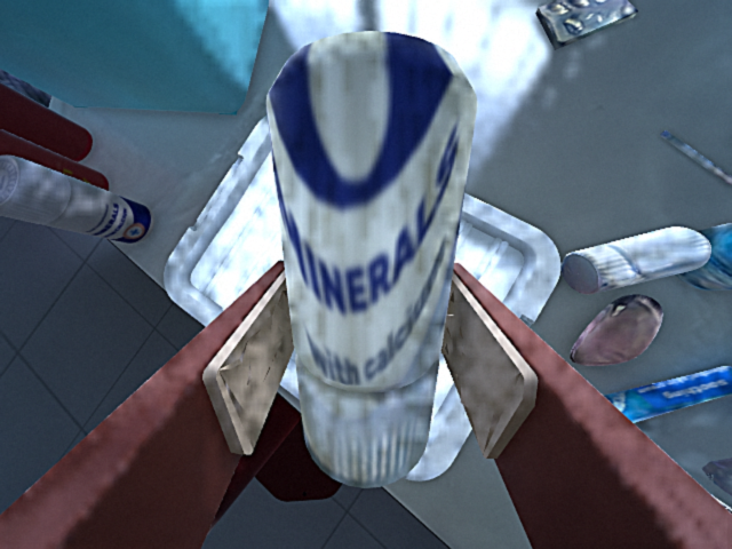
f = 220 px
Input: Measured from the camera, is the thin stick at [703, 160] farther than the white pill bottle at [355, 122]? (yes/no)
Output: yes
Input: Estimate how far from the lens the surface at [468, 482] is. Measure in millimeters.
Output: Close to 175 mm.
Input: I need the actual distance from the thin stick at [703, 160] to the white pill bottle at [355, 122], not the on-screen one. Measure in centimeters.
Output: 32.1 cm
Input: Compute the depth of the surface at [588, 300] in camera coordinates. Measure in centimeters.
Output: The surface at [588, 300] sits about 17.9 cm away.
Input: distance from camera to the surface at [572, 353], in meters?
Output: 0.163 m from the camera.
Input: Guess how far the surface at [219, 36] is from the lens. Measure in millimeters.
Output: Its depth is about 198 mm.
